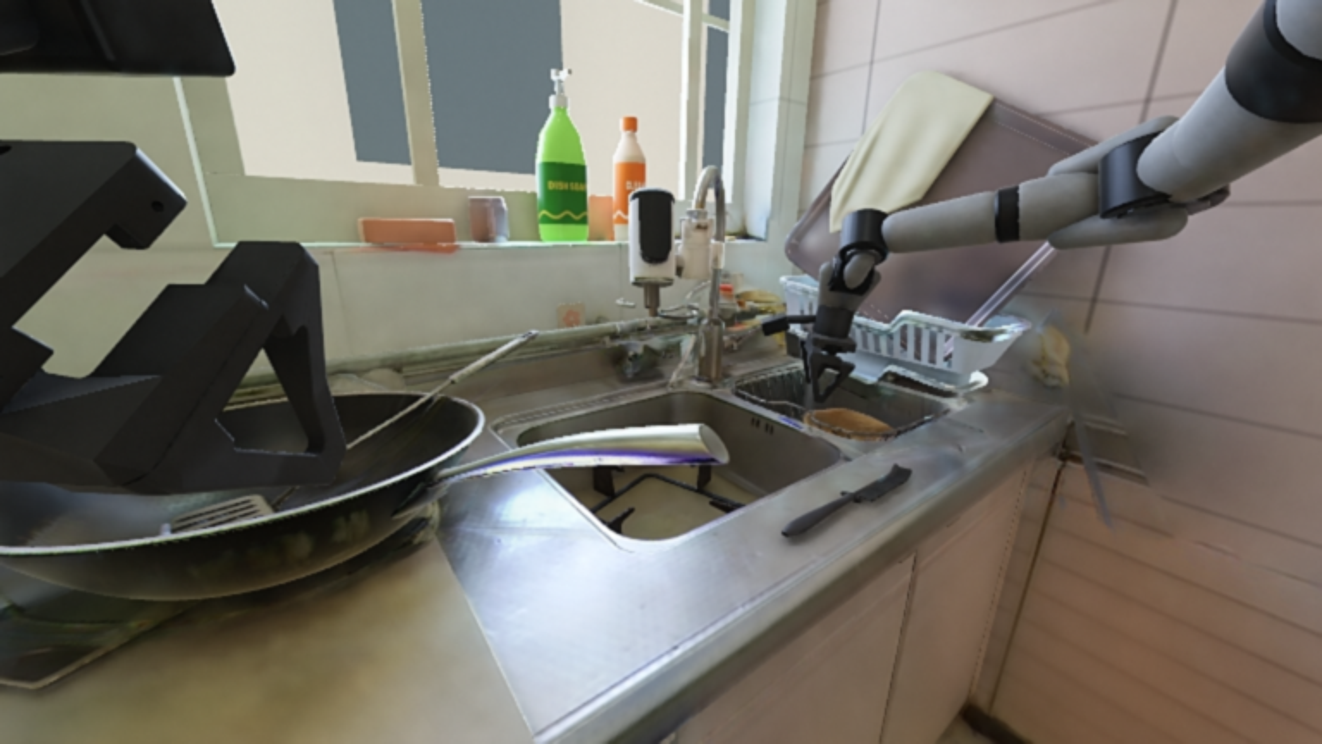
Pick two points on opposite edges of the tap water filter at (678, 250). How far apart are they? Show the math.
Physical span ≈ 12.9 cm
Endpoints: (630, 253), (724, 249)
Apparent span = √((724 - 630)² + (253 - 249)²) = 94 px
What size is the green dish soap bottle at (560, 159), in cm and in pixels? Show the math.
Physical span ≈ 21.6 cm
Endpoints: (557, 106), (565, 242)
Apparent span = √((565 - 557)² + (242 - 106)²) = 136 px
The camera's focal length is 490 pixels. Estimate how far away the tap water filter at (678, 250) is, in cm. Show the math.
Depth = focal length · physical span / apparent span = 490 · 12.9 / 94 = 67.2 cm
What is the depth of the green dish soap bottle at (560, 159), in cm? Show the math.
Depth = focal length · physical span / apparent span = 490 · 21.6 / 136 = 77.8 cm
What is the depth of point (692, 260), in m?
0.67
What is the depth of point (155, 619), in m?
0.34
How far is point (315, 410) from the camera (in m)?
0.15
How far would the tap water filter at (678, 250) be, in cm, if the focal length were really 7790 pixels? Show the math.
Depth = focal length · physical span / apparent span = 7790 · 12.9 / 94 = 1069.1 cm
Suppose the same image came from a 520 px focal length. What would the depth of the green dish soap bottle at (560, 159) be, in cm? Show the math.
Depth = focal length · physical span / apparent span = 520 · 21.6 / 136 = 82.6 cm
